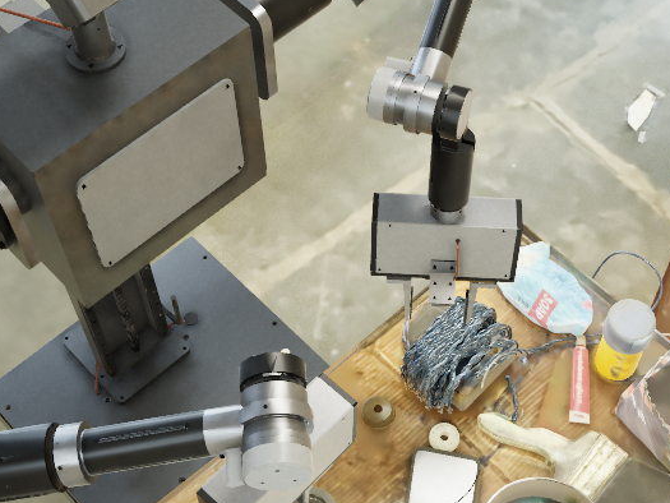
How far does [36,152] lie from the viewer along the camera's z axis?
1218 mm

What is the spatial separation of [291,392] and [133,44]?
592mm

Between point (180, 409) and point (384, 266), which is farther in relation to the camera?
point (180, 409)

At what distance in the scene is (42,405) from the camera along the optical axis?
2149 millimetres

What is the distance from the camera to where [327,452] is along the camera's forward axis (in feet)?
3.384

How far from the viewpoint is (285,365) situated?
2.815 feet

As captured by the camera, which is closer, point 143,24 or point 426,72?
point 426,72

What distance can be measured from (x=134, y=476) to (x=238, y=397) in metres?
0.234

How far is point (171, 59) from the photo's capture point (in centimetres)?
128.4

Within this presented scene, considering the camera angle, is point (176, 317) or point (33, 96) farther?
point (176, 317)

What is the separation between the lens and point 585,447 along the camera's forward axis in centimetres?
139.6

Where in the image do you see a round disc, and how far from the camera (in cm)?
[368, 410], 143.1 cm

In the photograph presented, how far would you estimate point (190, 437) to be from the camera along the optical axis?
849 mm

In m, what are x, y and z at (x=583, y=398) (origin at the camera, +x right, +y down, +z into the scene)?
(0.308, 0.182, 1.438)

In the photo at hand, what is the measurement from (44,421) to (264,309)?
1.508ft

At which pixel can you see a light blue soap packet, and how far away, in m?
[541,282], 1.476 m

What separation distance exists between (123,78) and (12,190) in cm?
17.3

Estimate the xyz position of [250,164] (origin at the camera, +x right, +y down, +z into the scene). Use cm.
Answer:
(-10.8, -11.2, 149.8)

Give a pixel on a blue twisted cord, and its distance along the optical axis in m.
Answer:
(446, 359), 1.389 m

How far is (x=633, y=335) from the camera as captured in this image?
1.368 m
